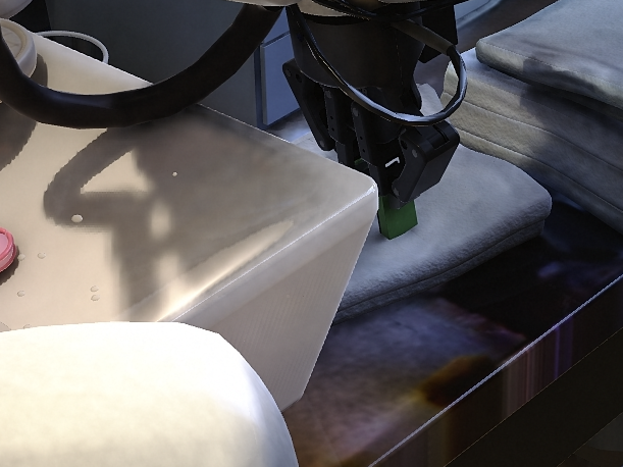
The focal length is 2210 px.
Pixel (192, 277) lies at roughly 45.9 inches from the camera.
The depth offset of pixel (44, 208) relative to pixel (130, 323) is 25.1 inches.
Pixel (52, 43) has a depth from the camera of 51.9 inches.
The distance between the lens and pixel (234, 374) is 23.7 inches.
Between pixel (254, 443) and pixel (404, 328), the nearer to the camera turns out to be pixel (254, 443).
The 3D distance between pixel (130, 323) and pixel (52, 43) comes to 28.3 inches.
